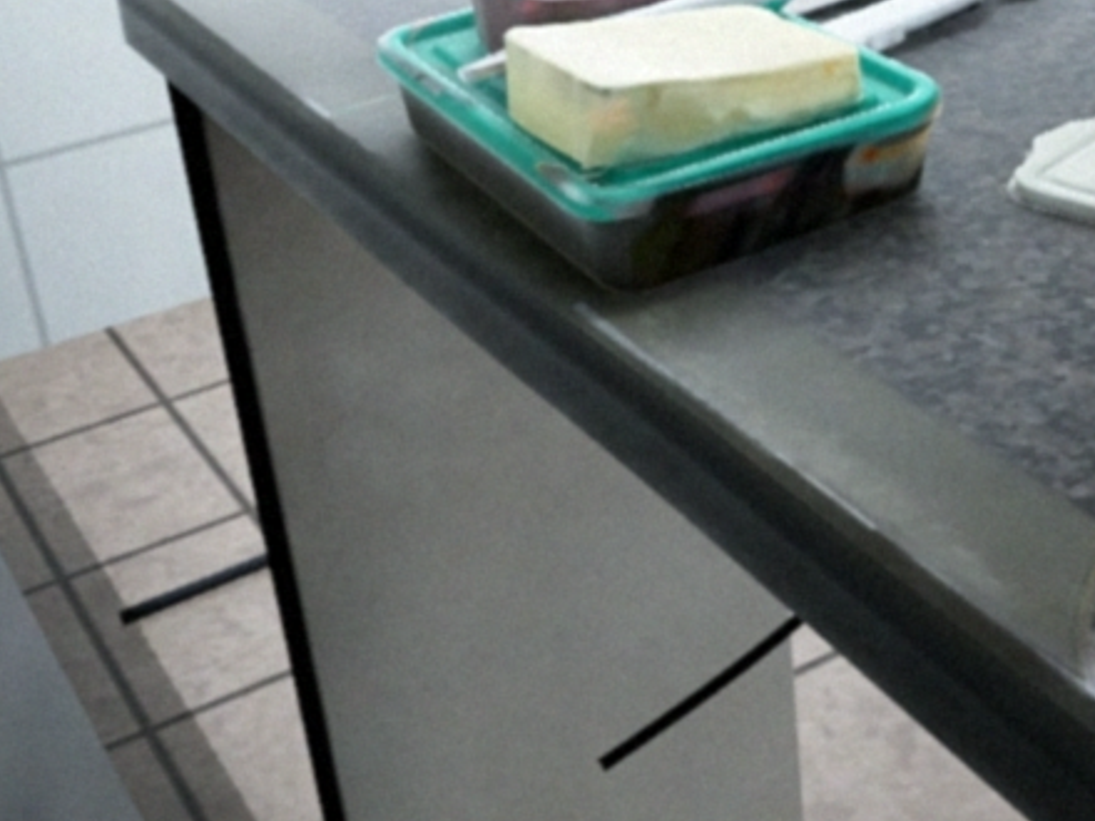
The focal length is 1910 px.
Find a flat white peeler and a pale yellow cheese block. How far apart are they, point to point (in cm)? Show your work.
Flat white peeler: at (899, 28), depth: about 106.2 cm
Pale yellow cheese block: at (551, 78), depth: about 82.7 cm
Gap in the image plane: about 17.6 cm
Depth gap = 106.2 - 82.7 = 23.5 cm
Straight-line distance = sqrt(gap in the image plane^2 + depth gap^2) = sqrt(17.6^2 + 23.5^2) = 29.4 cm
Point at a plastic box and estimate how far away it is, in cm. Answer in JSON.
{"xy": [770, 212], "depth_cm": 83.4}
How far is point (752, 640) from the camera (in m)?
1.650
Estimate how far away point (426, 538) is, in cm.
142.3
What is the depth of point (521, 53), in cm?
84.5
